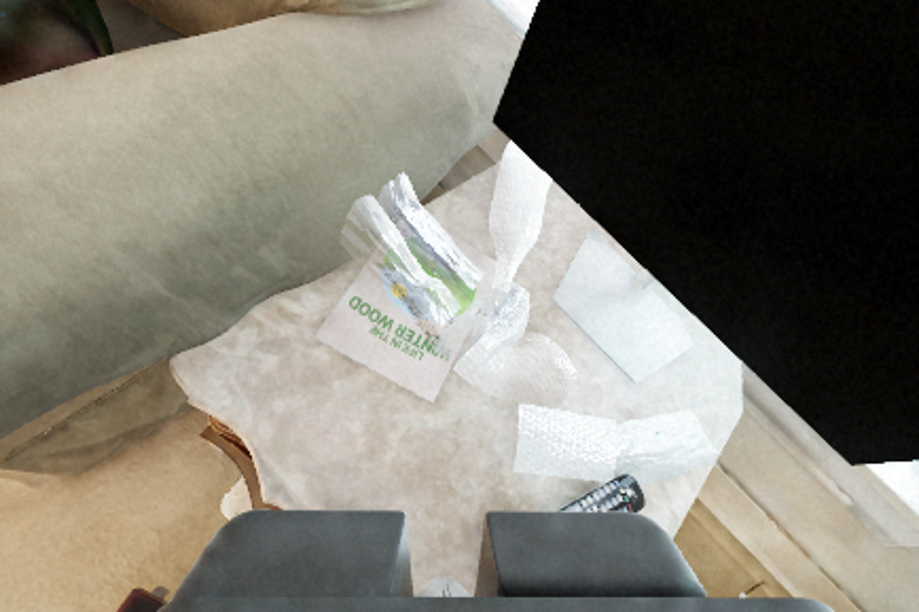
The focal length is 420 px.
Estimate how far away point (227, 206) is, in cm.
38.3
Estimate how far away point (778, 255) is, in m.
0.416
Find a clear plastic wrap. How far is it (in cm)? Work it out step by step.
Pixel: (541, 437)
Opposite edges: (562, 476), (569, 413)
Apparent size = sqrt((569 - 562)^2 + (476 - 413)^2) = 63 px
Actual size ≈ 7.6 cm
Depth = focal length * actual size / apparent size = 420 * 7.6 / 63 = 50.7 cm
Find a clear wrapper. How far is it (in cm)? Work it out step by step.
Pixel: (403, 276)
Opposite edges: (349, 212), (447, 319)
Apparent size = sqrt((447 - 349)^2 + (319 - 212)^2) = 145 px
Actual size ≈ 15.8 cm
Depth = focal length * actual size / apparent size = 420 * 15.8 / 145 = 45.8 cm
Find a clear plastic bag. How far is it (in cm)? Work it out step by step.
Pixel: (416, 225)
Opposite edges: (385, 185), (472, 293)
Apparent size = sqrt((472 - 385)^2 + (293 - 185)^2) = 139 px
Actual size ≈ 15.9 cm
Depth = focal length * actual size / apparent size = 420 * 15.9 / 139 = 48.0 cm
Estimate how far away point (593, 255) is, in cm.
66.3
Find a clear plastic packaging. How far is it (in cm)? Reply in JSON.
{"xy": [469, 337], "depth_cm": 45.3}
